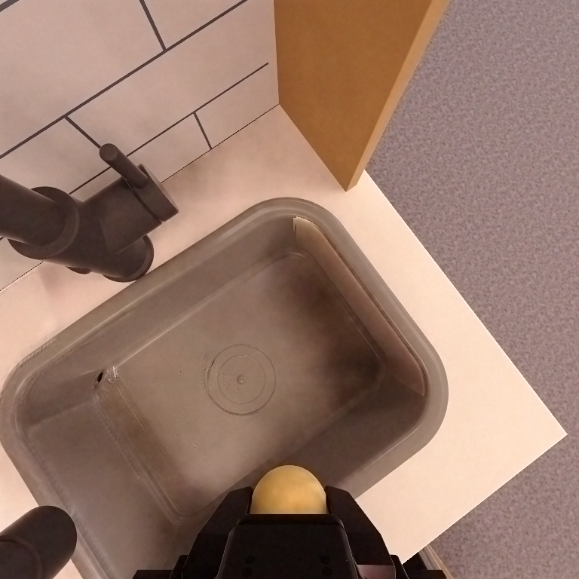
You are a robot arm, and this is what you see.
If you measured from the camera, would point (203, 486) or point (237, 574) be closer?
=> point (237, 574)
How far off is point (4, 156) from whoever took this picture?
=> around 12.2 cm
So how far is point (16, 271) from point (68, 271)?
=> around 2.7 cm
Straight-line distance, point (237, 574) to point (203, 486)?
=> around 21.2 cm
How long would a straight line from point (100, 200) to point (427, 30) be?
=> around 14.5 cm
Quick one: depth of point (427, 30)?
=> around 8.8 cm
Guess how far point (68, 271) is from the lens.
=> around 19.1 cm
